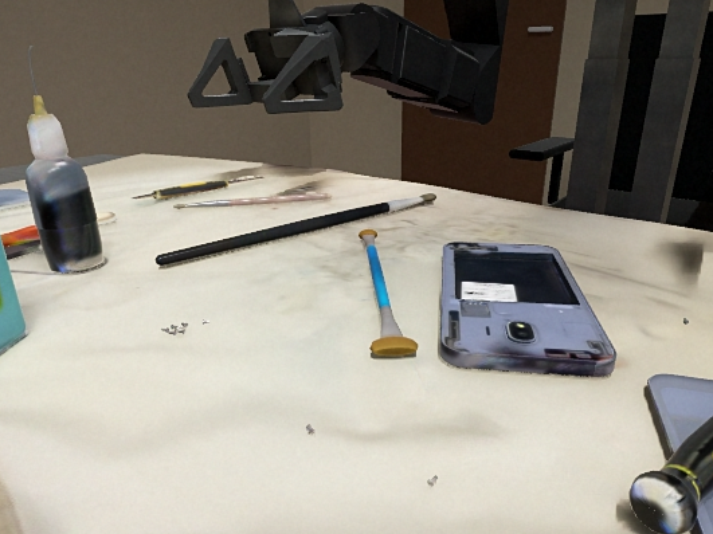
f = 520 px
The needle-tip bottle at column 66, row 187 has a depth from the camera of 331 mm.
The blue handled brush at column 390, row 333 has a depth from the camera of 253 mm.
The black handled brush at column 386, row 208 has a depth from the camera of 464 mm.
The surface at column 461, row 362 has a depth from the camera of 232 mm.
